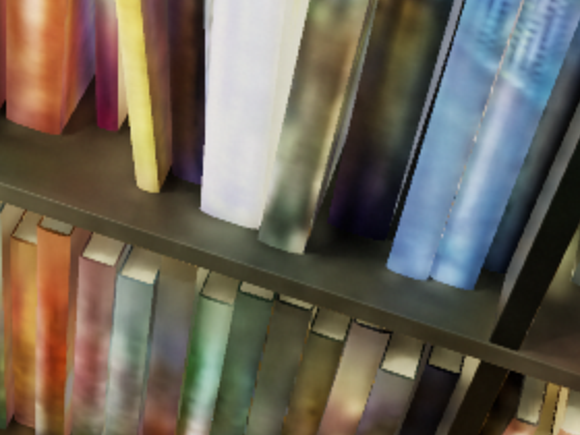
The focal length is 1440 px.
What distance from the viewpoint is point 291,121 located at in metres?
0.670

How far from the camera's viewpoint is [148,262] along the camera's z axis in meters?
0.876

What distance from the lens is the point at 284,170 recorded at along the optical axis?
27.52 inches

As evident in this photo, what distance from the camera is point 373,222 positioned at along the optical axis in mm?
750

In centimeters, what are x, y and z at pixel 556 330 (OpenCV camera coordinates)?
(13.8, 5.9, 74.2)

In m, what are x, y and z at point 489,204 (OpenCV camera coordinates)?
(0.097, -0.006, 0.694)

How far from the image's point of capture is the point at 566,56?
0.630 m

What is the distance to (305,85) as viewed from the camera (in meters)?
0.648

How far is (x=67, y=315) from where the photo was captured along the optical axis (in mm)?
913

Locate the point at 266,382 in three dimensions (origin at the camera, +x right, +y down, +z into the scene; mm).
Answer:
(-15, 103, 918)

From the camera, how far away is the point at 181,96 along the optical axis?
71.2 centimetres

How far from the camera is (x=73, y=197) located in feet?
2.468
